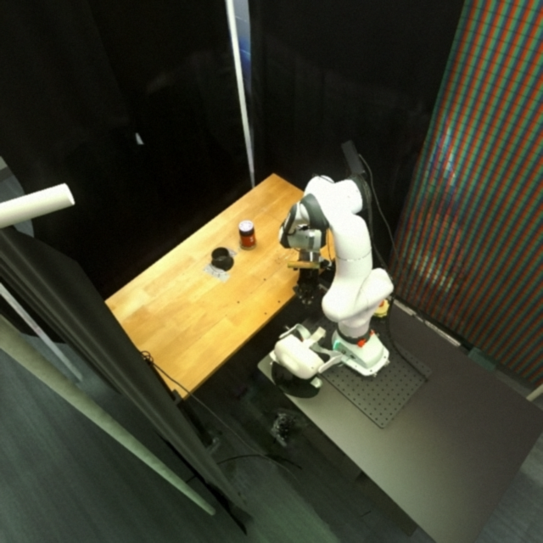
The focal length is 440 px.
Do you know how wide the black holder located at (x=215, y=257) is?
~0.4 ft
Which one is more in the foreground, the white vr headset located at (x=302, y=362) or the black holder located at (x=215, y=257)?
the white vr headset
